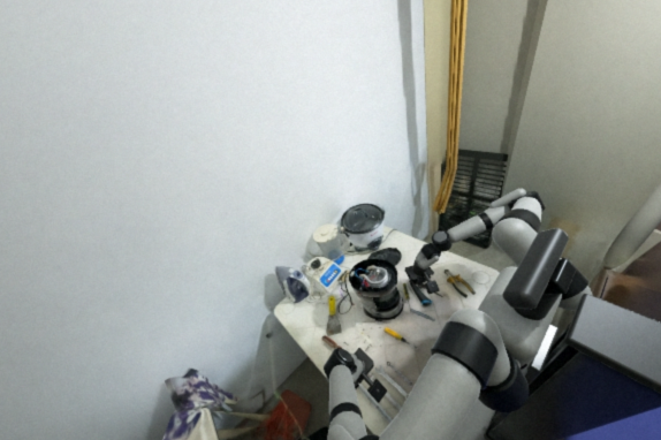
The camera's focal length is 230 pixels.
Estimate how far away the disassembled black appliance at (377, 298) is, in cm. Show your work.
True size ≈ 28.0 cm
Endpoints: (369, 259), (382, 321)
Size in the image = sqrt((382 - 369)^2 + (321 - 259)^2) = 63 px
Depth = focal length * true size / size in the image = 230 * 28.0 / 63 = 102.2 cm
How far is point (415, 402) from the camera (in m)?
0.328
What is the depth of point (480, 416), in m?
1.069
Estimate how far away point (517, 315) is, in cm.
44.9
